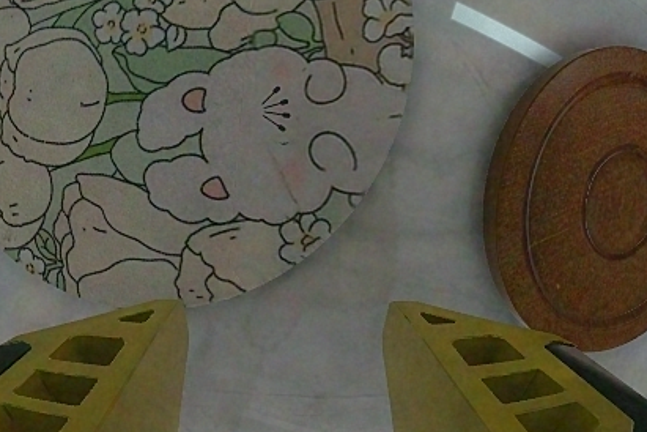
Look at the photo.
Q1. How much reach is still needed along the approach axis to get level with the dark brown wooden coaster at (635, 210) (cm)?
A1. 3.5 centimeters.

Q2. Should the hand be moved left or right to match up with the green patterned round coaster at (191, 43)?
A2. Left.

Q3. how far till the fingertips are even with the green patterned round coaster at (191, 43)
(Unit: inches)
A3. 2.5 inches.

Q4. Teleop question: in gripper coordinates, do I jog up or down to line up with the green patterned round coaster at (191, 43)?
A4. Up.

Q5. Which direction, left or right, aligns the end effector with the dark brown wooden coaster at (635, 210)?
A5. Right.

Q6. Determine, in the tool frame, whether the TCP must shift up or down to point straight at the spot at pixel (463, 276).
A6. Down.

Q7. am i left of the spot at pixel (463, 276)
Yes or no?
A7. Yes.

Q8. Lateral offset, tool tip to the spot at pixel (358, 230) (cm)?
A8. Right 2.3 centimeters.

